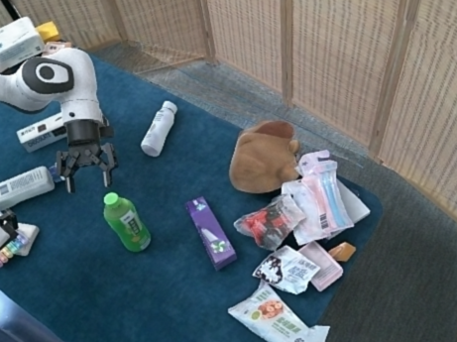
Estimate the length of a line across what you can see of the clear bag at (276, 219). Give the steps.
Actual span ≈ 12.2 cm
Edge pixels: (253, 236), (297, 206)
Span in pixels = √((297 − 253)² + (236 − 206)²) = 53 px
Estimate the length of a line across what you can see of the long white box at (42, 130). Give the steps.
Actual span ≈ 6.8 cm
Edge pixels: (38, 122), (48, 144)
Span in pixels = √((48 − 38)² + (144 − 122)²) = 24 px
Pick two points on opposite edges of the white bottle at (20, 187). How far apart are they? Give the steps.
Actual span ≈ 6.5 cm
Edge pixels: (16, 176), (25, 199)
Span in pixels = √((25 − 16)² + (199 − 176)²) = 25 px
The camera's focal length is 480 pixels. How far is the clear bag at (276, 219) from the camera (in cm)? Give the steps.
Distance from the camera = focal length × actual span ÷ span in pixels = 480 × 12.2 ÷ 53 = 110.5 cm
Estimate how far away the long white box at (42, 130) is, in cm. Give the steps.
Distance from the camera = focal length × actual span ÷ span in pixels = 480 × 6.8 ÷ 24 = 136.0 cm
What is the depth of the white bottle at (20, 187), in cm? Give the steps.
Distance from the camera = focal length × actual span ÷ span in pixels = 480 × 6.5 ÷ 25 = 124.8 cm
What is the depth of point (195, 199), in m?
1.21
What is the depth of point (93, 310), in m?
1.12
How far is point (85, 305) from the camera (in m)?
1.13
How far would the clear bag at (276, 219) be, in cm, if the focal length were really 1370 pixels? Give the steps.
Distance from the camera = focal length × actual span ÷ span in pixels = 1370 × 12.2 ÷ 53 = 315.4 cm
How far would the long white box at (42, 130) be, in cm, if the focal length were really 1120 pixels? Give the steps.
Distance from the camera = focal length × actual span ÷ span in pixels = 1120 × 6.8 ÷ 24 = 317.3 cm
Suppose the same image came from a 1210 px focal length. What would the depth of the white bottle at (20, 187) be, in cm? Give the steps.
Distance from the camera = focal length × actual span ÷ span in pixels = 1210 × 6.5 ÷ 25 = 314.6 cm
